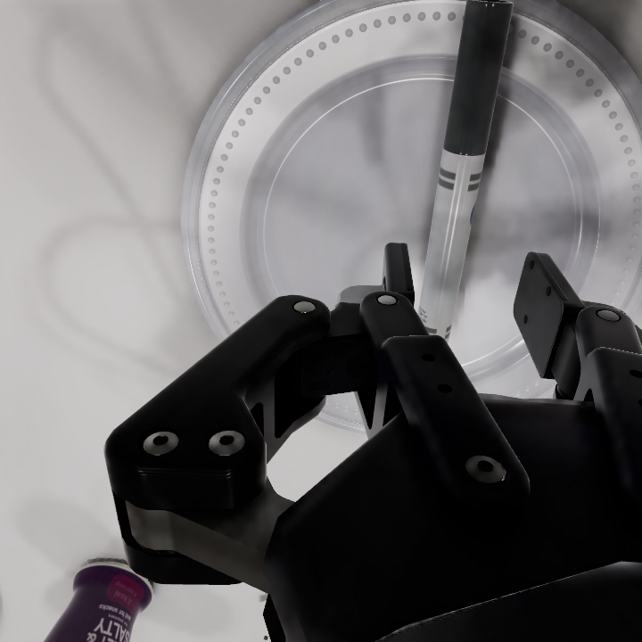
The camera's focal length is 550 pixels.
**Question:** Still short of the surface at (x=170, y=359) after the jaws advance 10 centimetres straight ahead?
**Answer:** no

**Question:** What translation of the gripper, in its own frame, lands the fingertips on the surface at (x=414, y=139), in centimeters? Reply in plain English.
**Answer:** To touch the surface at (x=414, y=139), the robot must shift its gripper 1.3 centimetres left, 2.9 centimetres up and 5.6 centimetres forward.

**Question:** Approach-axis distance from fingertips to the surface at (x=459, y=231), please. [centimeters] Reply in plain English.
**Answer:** Counting only the direction the gripper points, the surface at (x=459, y=231) is ahead of the jaw tips by 3.6 centimetres.

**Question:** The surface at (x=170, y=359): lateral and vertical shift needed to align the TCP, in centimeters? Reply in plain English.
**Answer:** Relative to where the gripper currently aims, the surface at (x=170, y=359) lies 12.3 centimetres left and 7.3 centimetres down.

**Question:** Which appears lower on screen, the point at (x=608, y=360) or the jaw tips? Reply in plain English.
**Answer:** In the picture, the point at (x=608, y=360) appears lower than the jaw tips.

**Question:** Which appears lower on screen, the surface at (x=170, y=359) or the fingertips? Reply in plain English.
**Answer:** The surface at (x=170, y=359) is lower in the photo.

